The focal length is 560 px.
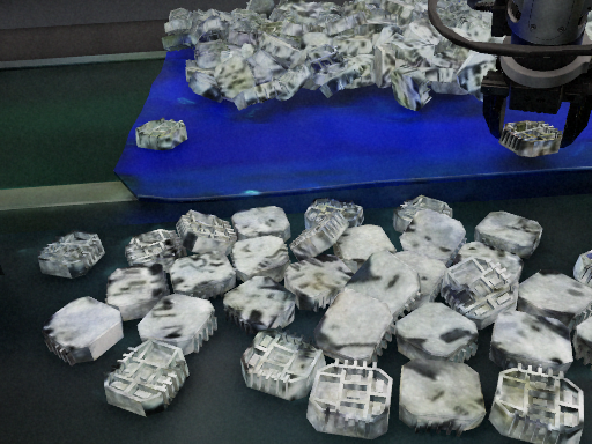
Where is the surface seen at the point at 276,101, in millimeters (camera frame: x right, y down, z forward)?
(-23, -146, 680)

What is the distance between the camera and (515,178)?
20.28 inches

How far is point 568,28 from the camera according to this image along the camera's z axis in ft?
1.220

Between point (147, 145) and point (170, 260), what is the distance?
178 millimetres

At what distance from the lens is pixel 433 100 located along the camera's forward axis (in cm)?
66.2

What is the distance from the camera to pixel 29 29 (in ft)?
3.891

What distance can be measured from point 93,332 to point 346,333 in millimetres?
169

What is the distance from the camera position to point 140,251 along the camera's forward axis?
1.524 ft

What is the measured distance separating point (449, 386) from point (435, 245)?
5.39 inches

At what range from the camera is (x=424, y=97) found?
2.033 ft

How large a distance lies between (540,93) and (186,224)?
0.292 m

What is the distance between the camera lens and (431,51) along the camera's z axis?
656 mm

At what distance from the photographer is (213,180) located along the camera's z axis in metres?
0.516

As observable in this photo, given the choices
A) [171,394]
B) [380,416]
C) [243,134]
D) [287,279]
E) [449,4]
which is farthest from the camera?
[449,4]

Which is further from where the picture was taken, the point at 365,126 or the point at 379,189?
the point at 365,126

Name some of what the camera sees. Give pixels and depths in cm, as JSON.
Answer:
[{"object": "pale grey block", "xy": [140, 389], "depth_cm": 34.3}]

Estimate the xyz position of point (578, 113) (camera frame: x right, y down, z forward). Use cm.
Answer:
(22.5, -8.6, 44.8)

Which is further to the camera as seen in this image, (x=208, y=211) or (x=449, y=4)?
(x=449, y=4)
